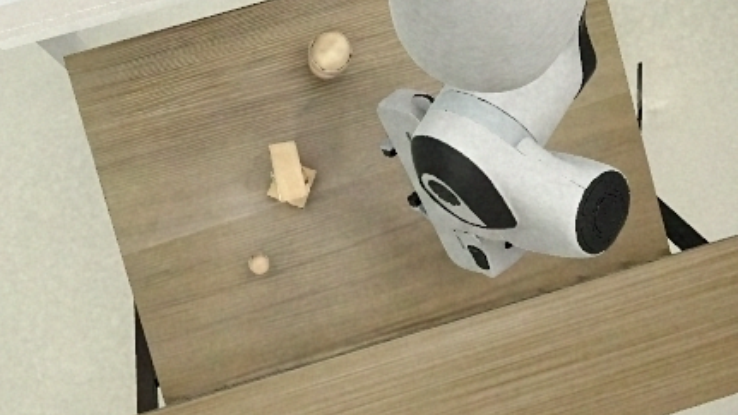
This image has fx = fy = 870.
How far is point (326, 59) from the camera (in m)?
0.94
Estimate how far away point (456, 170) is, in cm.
67.5
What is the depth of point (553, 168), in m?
0.68
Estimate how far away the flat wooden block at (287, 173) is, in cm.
93.1
